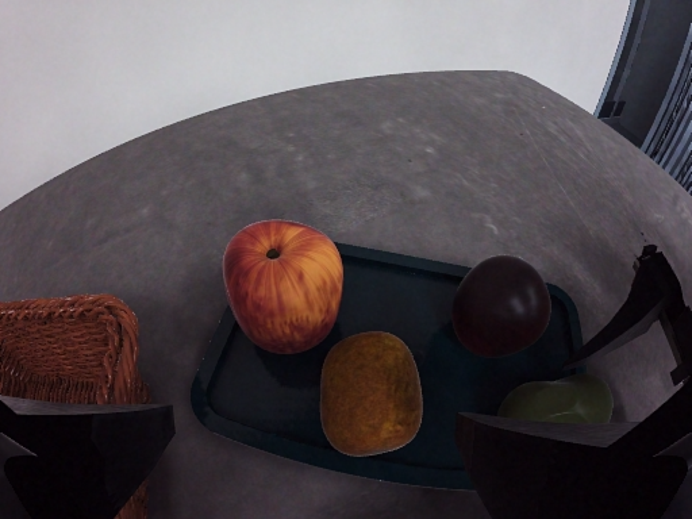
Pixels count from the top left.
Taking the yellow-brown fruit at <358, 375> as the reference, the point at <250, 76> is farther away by 29.6 cm.
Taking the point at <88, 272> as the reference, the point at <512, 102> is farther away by 26.5 cm.
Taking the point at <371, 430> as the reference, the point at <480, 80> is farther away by 44.4 cm.
